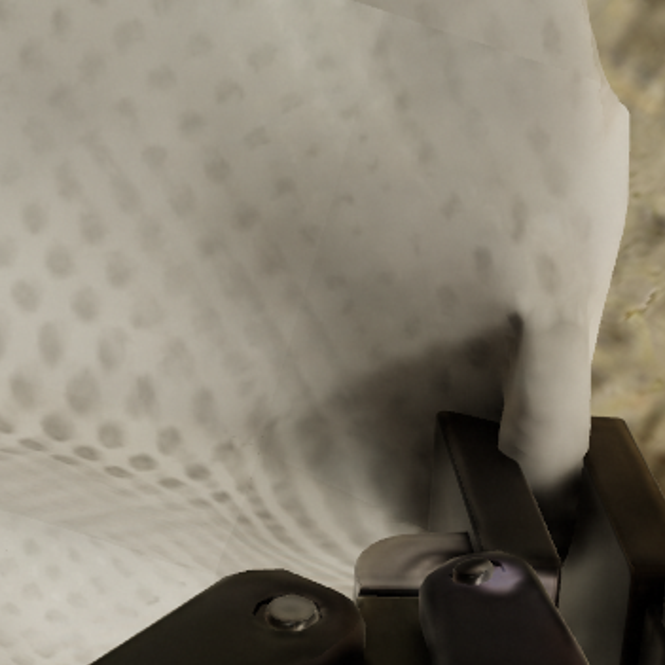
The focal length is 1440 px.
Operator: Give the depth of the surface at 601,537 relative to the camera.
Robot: Approx. 14.7 centimeters.
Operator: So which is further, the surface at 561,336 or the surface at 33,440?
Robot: The surface at 33,440.
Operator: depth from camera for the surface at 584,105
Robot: Approx. 15.8 centimeters.
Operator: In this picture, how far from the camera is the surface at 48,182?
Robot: Approx. 16.9 centimeters.
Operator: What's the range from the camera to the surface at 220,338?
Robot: Approx. 17.4 centimeters.
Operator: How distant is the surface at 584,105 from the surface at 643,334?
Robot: Approx. 12.7 centimeters.
